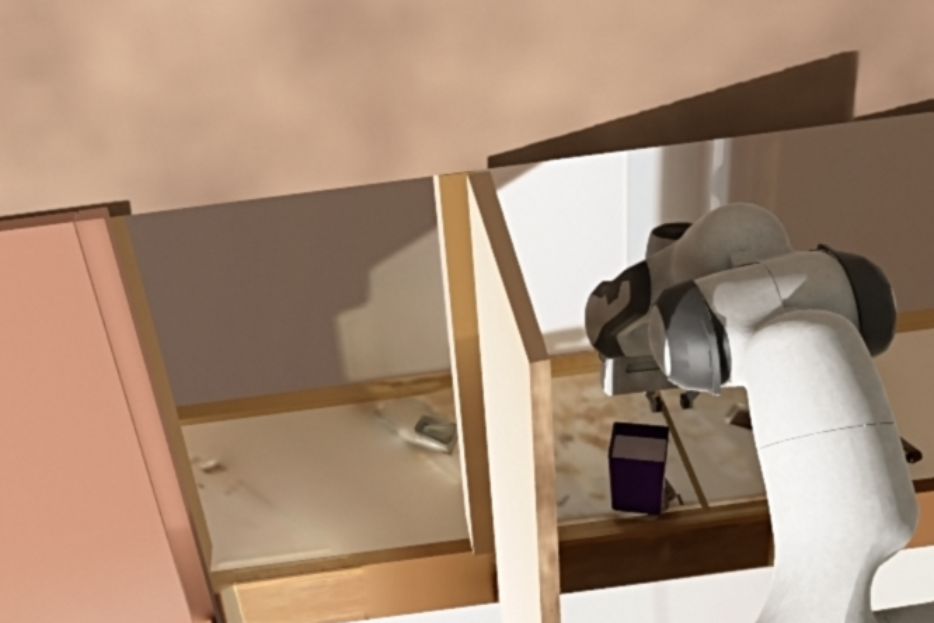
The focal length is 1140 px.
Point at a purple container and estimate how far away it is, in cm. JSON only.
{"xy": [635, 448], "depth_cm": 152.3}
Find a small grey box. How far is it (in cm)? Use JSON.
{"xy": [429, 435], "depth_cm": 167.7}
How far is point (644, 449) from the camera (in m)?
1.519
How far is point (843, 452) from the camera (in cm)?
88.4
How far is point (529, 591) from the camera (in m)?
1.098
